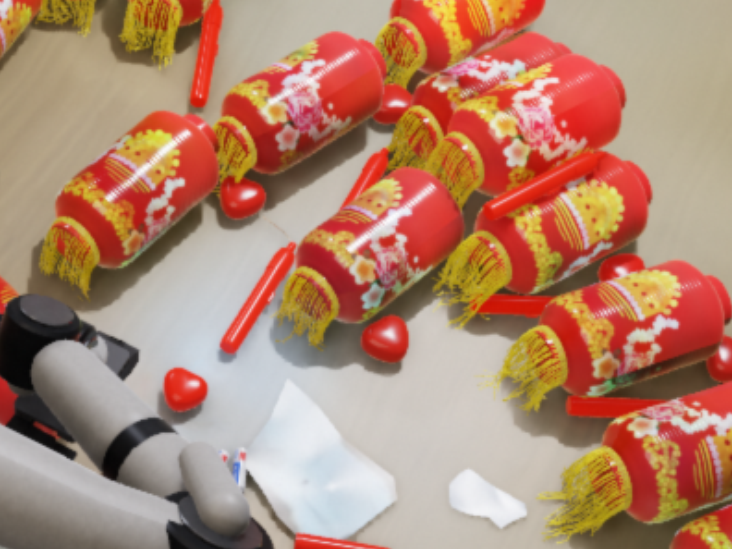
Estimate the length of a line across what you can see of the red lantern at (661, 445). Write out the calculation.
Physical span ≈ 10.6 cm
Edges: (649, 407), (683, 514)
Span in pixels = sqrt((683 - 649)^2 + (514 - 407)^2) = 112 px
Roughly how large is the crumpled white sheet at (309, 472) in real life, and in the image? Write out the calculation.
Physical span ≈ 13.9 cm
Edges: (263, 428), (363, 524)
Span in pixels = sqrt((363 - 263)^2 + (524 - 428)^2) = 139 px
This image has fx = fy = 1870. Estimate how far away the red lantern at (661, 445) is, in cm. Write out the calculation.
Depth = focal length * physical span / span in pixels = 1870 * 10.6 / 112 = 177.0 cm
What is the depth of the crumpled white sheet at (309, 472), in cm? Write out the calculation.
Depth = focal length * physical span / span in pixels = 1870 * 13.9 / 139 = 187.0 cm
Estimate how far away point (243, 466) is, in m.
1.86
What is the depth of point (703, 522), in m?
1.76
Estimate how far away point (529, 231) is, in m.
1.93
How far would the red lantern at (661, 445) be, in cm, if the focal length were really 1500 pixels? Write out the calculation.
Depth = focal length * physical span / span in pixels = 1500 * 10.6 / 112 = 142.0 cm
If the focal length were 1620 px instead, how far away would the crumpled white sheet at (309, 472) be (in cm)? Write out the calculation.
Depth = focal length * physical span / span in pixels = 1620 * 13.9 / 139 = 162.0 cm
